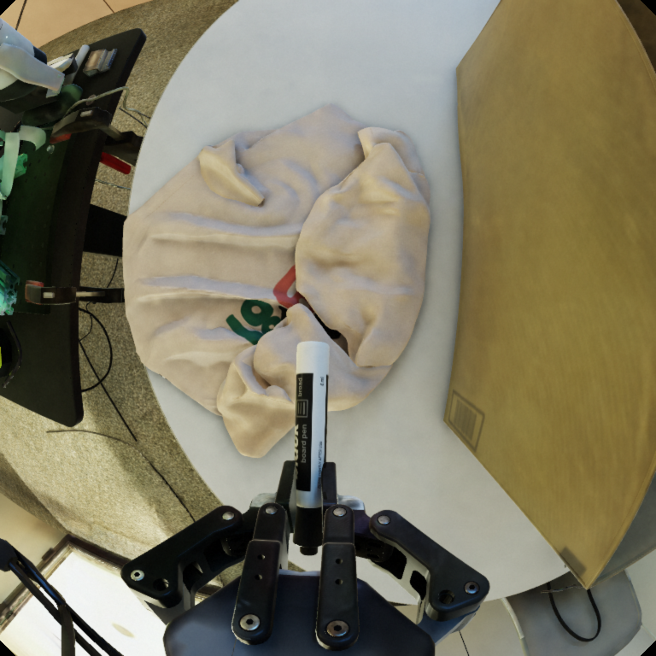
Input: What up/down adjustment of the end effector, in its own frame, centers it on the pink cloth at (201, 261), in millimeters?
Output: You need 122 mm up.
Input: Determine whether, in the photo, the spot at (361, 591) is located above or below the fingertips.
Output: The spot at (361, 591) appears below the fingertips in the photo.
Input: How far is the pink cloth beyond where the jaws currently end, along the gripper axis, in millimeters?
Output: It's 179 mm.
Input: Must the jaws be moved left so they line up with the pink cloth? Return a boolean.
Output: true
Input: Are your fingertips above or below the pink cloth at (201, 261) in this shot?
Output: In the shot, the fingertips are below the pink cloth at (201, 261).
